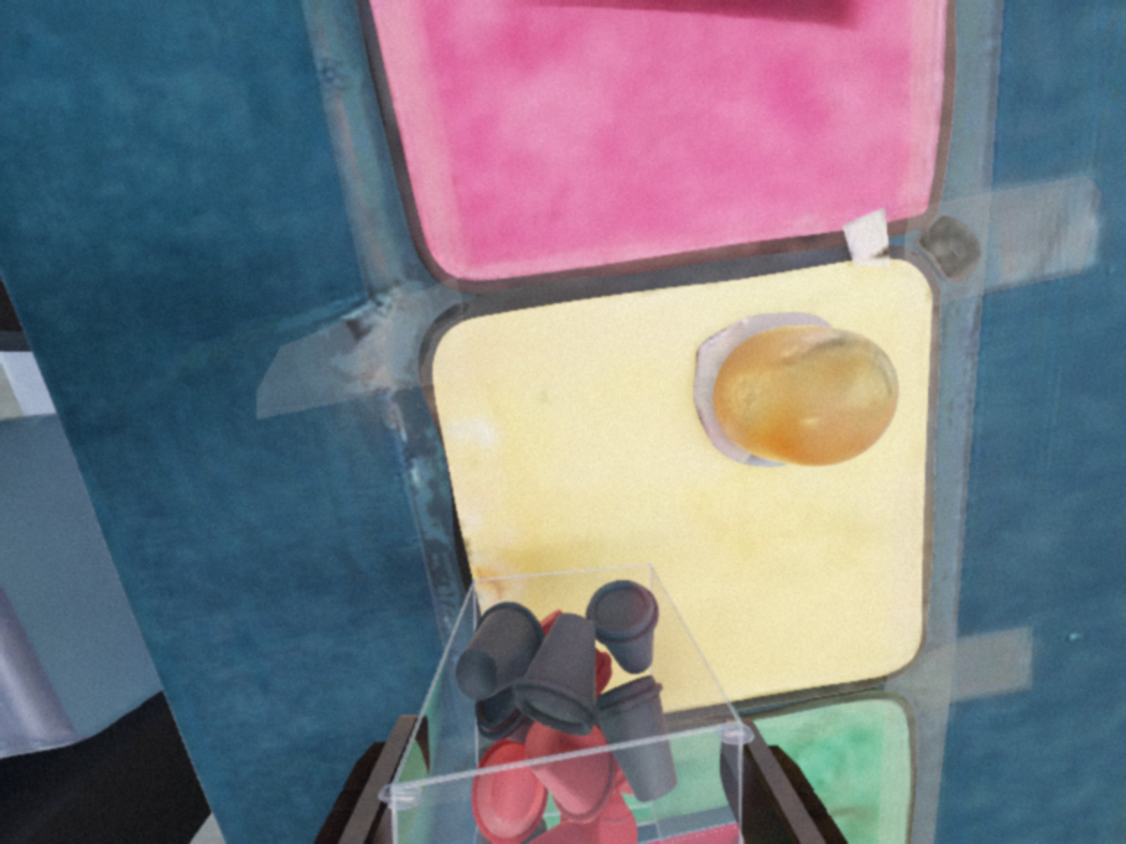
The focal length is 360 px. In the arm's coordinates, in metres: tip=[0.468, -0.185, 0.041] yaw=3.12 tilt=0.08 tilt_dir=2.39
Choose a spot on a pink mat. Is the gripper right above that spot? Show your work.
Pink mat: pixel (808, 131)
Where the gripper would land: (572, 701)
Gap right in the picture ≈ 0.130 m
Gap up in the picture ≈ 0.223 m
Picture right, in the arm's axes = (cos(yaw), sin(yaw)) = (cos(3.12), sin(3.12)) = (-1.000, 0.022)
Picture up, in the arm's axes = (-sin(yaw), cos(yaw)) = (-0.022, -1.000)
Move = gap right × picture right + gap up × picture up = 0.130 × (-1.000, 0.022) + 0.223 × (-0.022, -1.000) = (-0.135, -0.220) m
Target = tip + move = (0.468, -0.185) + (-0.135, -0.220) = (0.333, -0.405) m
Length of the move = √((-0.135)² + (-0.220)²) = 0.258 m
Lined up (within 0.02 m)? 0.258 ≥ 0.02, so no
